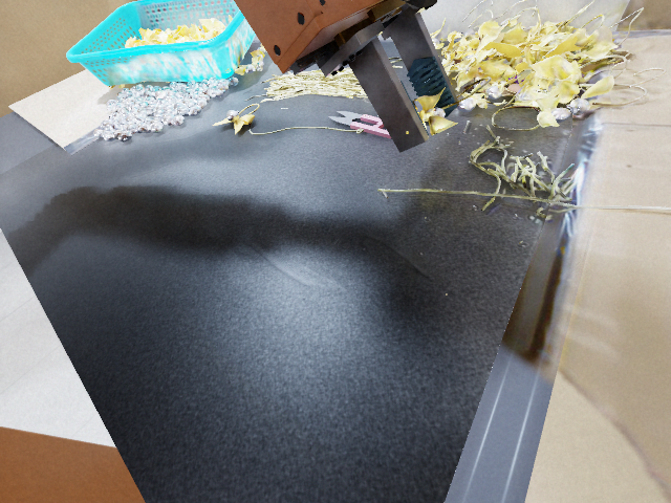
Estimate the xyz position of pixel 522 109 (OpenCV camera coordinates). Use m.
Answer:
(0.181, -0.137, 0.297)

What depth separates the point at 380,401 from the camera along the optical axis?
16.2cm

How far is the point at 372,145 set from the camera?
31.0cm

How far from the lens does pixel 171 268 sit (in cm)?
25.7

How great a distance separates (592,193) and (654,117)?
0.341 ft

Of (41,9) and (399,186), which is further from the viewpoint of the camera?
(41,9)

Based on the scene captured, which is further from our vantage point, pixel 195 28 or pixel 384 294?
pixel 195 28

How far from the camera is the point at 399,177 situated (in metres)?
0.27

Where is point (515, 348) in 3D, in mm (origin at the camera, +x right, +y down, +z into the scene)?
(96, 52, 164)

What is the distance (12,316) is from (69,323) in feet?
5.41

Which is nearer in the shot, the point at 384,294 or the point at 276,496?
the point at 276,496

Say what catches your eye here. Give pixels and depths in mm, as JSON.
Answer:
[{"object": "yellow bow", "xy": [429, 114], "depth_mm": 227}]

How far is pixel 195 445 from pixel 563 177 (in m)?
0.30

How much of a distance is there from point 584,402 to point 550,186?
15.8cm

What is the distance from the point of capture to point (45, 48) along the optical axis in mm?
653

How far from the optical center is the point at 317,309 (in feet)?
0.67

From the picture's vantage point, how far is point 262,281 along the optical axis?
229 millimetres

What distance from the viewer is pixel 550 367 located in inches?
5.82
